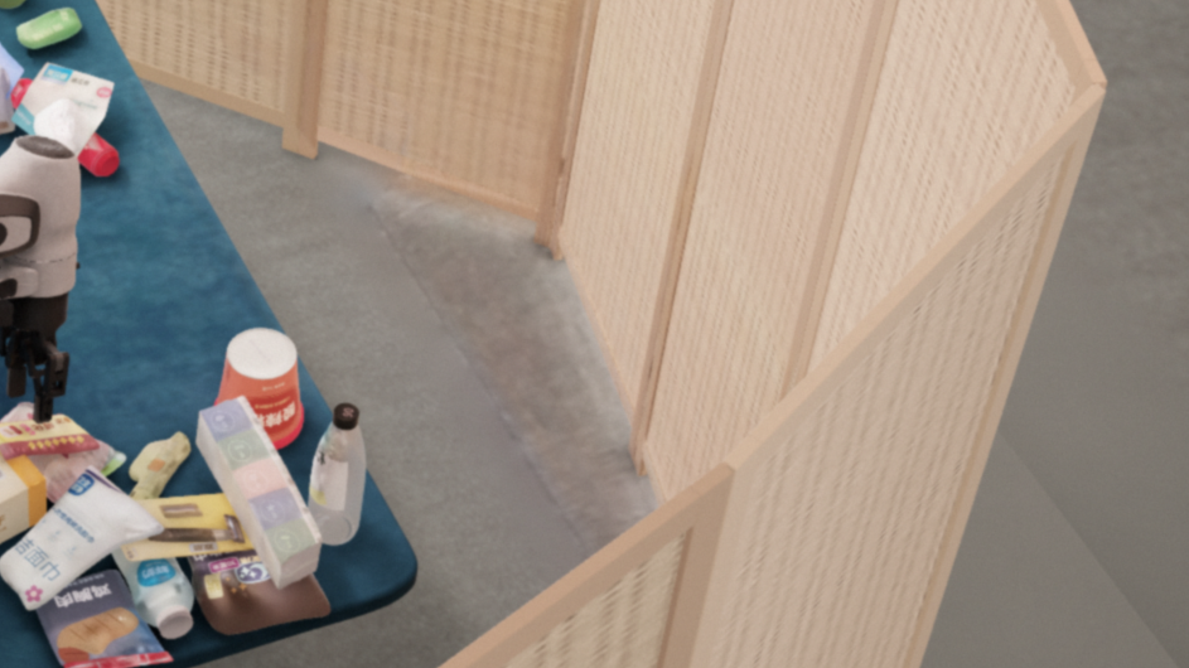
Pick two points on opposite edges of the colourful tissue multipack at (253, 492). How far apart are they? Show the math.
Actual span ≈ 7.9 cm
Edges: (232, 505), (288, 473)
Span in pixels = √((288 - 232)² + (505 - 473)²) = 64 px
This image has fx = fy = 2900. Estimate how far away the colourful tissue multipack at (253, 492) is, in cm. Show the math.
Depth = focal length · actual span / span in pixels = 2900 · 7.9 / 64 = 358.0 cm
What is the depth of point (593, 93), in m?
4.67
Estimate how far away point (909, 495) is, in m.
2.98
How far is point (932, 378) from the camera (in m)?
2.81
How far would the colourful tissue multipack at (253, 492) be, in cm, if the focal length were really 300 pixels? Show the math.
Depth = focal length · actual span / span in pixels = 300 · 7.9 / 64 = 37.0 cm
